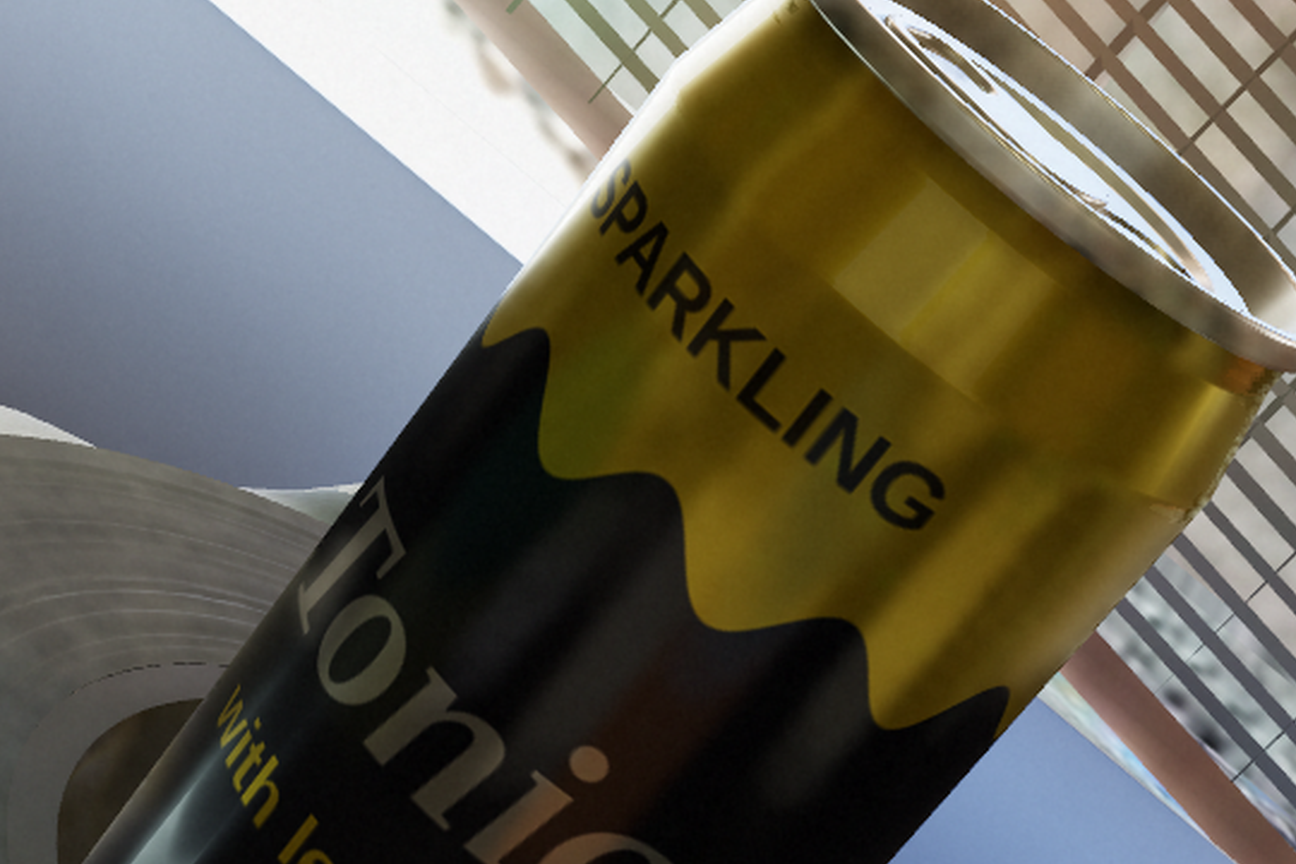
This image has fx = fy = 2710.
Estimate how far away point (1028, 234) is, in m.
0.197
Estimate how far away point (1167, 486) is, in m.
0.211
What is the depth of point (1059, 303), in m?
0.199
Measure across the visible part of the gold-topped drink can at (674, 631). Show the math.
True size ≈ 5.4 cm
Endpoints: (419, 408), (910, 837)
Size in the image = sqrt((910 - 419)^2 + (837 - 408)^2) = 652 px
